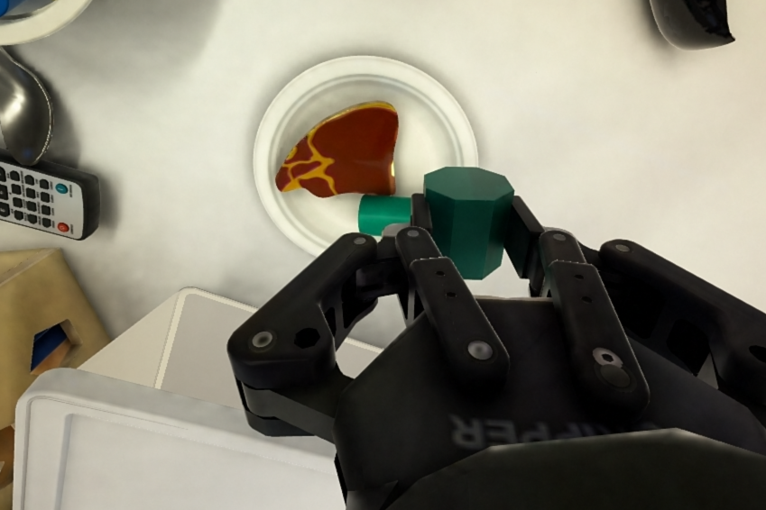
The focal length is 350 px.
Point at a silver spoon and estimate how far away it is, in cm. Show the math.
Position in the image: (21, 95)
Opposite edges: (12, 57), (37, 162)
Span in the image = √((37 - 12)² + (162 - 57)²) = 108 px
Actual span ≈ 6.4 cm
Depth = focal length · actual span / span in the image = 350 · 6.4 / 108 = 20.7 cm
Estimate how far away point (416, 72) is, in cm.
21.1
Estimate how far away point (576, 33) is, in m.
0.219
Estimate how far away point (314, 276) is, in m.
0.100
